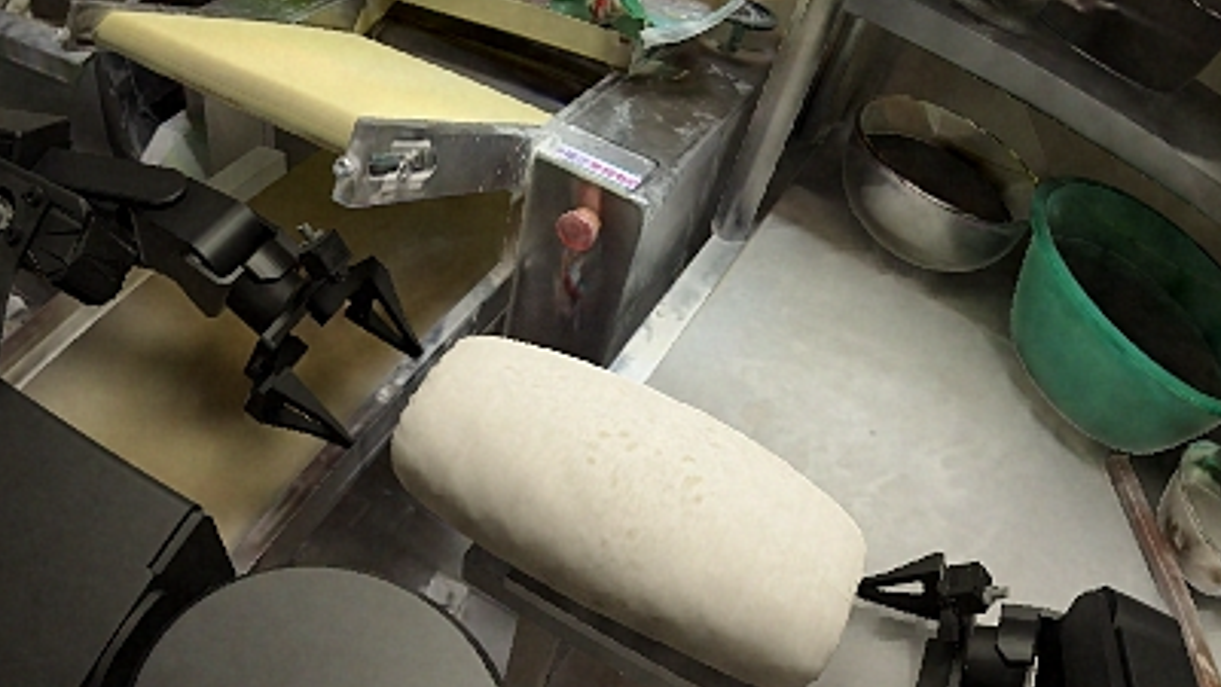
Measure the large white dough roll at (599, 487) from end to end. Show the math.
Physical span ≈ 32.1 cm
Opposite edges: (412, 393), (848, 612)
Span in pixels = √((848 − 412)² + (612 − 393)²) = 488 px
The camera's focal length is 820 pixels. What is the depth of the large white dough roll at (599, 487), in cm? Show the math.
Distance from the camera = focal length × physical span / span in pixels = 820 × 32.1 / 488 = 53.9 cm
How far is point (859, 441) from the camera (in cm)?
75.1
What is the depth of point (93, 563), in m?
0.205
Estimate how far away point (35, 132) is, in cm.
49.4
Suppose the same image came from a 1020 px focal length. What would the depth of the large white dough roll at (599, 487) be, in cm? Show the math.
Distance from the camera = focal length × physical span / span in pixels = 1020 × 32.1 / 488 = 67.1 cm
